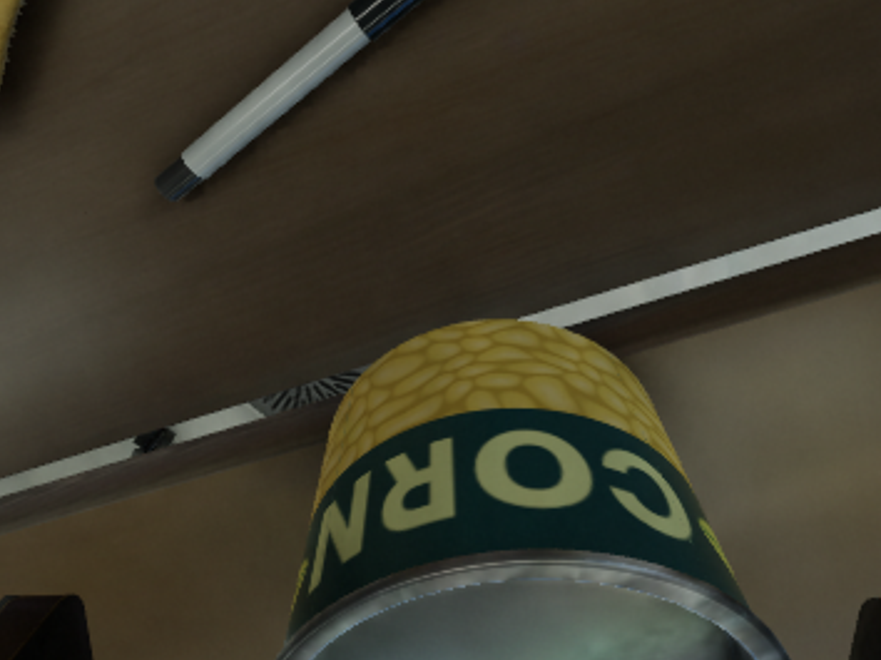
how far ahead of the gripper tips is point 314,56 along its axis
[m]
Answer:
0.145m
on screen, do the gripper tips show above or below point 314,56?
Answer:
below
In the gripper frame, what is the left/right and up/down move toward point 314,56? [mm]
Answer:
36mm to the left, 85mm up
